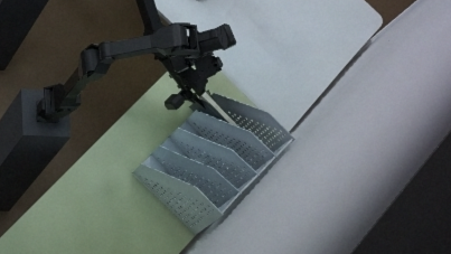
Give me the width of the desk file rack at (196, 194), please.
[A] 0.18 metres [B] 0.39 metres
[B]
